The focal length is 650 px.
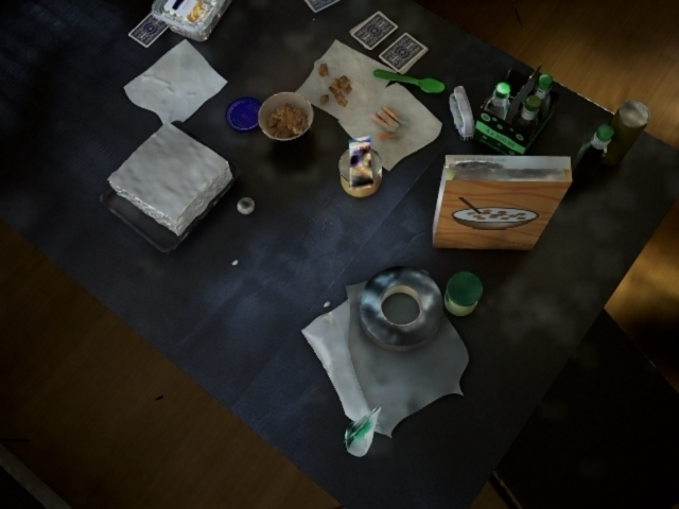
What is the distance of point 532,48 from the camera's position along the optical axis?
230.4cm

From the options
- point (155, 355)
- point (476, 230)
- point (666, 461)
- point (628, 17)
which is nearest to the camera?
point (476, 230)

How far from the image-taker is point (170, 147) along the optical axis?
1.291 metres

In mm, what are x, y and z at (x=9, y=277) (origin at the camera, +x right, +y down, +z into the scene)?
(-1075, 74, 2116)

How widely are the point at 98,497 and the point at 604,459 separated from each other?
1363mm

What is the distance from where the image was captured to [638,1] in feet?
7.699

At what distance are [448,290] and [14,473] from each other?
1367 millimetres

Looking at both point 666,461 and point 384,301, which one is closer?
point 384,301

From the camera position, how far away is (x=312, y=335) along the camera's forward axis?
122.0 centimetres

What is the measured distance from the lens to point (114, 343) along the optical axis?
2015mm

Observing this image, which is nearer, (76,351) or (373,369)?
(373,369)

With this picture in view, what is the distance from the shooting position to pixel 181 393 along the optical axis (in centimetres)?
194.7

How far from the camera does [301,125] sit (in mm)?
1341

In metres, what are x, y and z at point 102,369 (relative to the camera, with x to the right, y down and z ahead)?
(-0.725, 0.352, 1.988)

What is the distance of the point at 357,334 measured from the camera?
1216mm

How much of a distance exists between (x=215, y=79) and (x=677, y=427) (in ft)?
4.114

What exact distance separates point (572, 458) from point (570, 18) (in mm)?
1635
